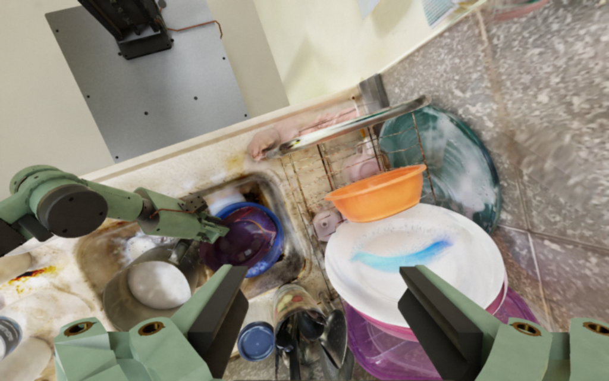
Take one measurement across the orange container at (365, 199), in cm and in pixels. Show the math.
Actual size ~ 12.8 cm
Opposite edges: (339, 210), (422, 182)
Size in the image = sqrt((422 - 339)**2 + (210 - 182)**2) = 88 px
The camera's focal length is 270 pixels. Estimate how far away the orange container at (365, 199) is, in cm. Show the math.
Distance = focal length * actual size / size in the image = 270 * 12.8 / 88 = 39.3 cm
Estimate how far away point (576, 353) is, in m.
0.06
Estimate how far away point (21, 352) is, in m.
0.51
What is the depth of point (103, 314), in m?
0.58
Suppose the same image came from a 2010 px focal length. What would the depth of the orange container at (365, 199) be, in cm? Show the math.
Distance = focal length * actual size / size in the image = 2010 * 12.8 / 88 = 292.4 cm
